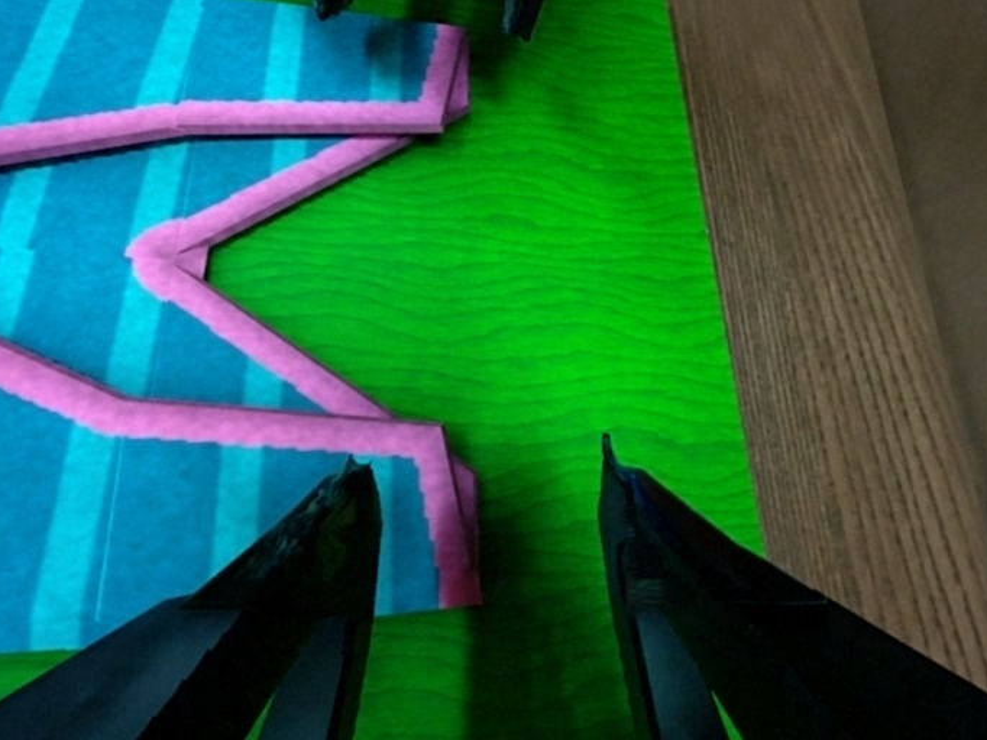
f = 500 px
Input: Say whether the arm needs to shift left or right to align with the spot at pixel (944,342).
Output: right
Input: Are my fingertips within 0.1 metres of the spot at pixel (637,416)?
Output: yes
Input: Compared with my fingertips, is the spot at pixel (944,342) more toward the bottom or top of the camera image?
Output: top
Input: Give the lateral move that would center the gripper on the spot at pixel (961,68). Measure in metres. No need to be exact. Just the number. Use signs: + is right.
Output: 0.24
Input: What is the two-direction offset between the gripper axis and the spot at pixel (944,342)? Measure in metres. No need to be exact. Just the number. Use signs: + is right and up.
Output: (0.23, -0.05)
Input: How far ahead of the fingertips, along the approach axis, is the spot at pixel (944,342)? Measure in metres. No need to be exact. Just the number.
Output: 0.15
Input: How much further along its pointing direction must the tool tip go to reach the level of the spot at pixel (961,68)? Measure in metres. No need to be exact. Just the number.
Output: 0.21
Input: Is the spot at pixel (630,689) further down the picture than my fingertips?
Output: yes
